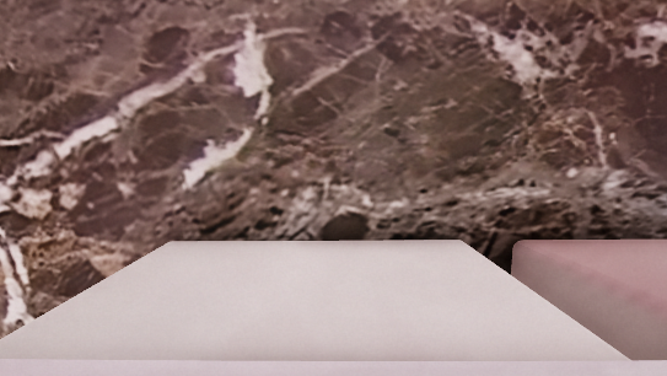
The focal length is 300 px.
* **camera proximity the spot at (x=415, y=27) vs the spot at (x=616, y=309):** The spot at (x=616, y=309)
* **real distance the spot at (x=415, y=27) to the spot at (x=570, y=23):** 5 centimeters
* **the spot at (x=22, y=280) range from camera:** 10 centimeters
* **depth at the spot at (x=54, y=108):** 10 centimeters
